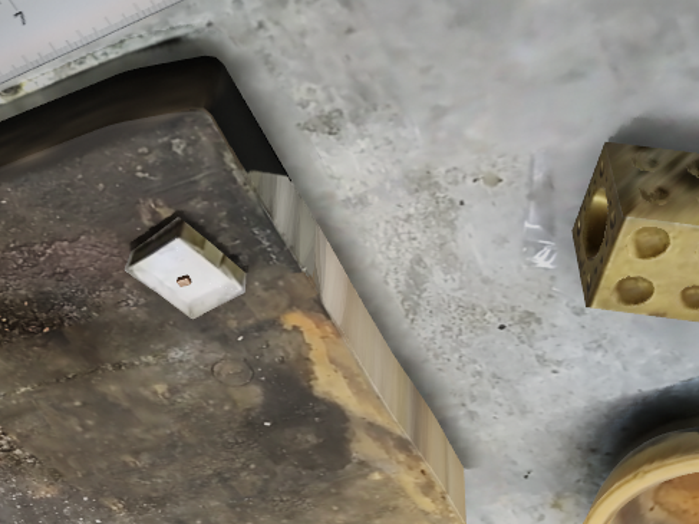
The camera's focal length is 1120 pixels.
point 170,346 / the small white box located at 145,263 distance: 46 mm.
range the large dark block located at 39,425 to point 180,145: 143 mm.
nearer to lens (the small white box located at 145,263 / the large dark block located at 39,425): The small white box.
the brass dapping block located at 672,236 depth estimate: 322 mm.
Distance (the brass dapping block located at 672,236, point 5,506): 271 mm.
point 183,415 depth: 391 mm.
